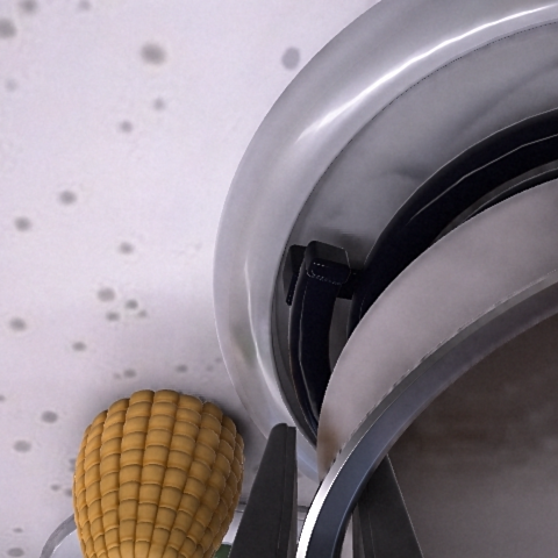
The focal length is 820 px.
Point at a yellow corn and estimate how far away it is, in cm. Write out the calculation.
Pixel: (169, 483)
Edge pixels: (74, 473), (243, 473)
Size in the image = 243 - 74 = 169 px
True size ≈ 3.3 cm
Depth = focal length · true size / size in the image = 820 · 3.3 / 169 = 16.0 cm
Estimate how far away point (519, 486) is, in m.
0.131
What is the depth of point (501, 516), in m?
0.134
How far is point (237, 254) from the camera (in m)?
0.143
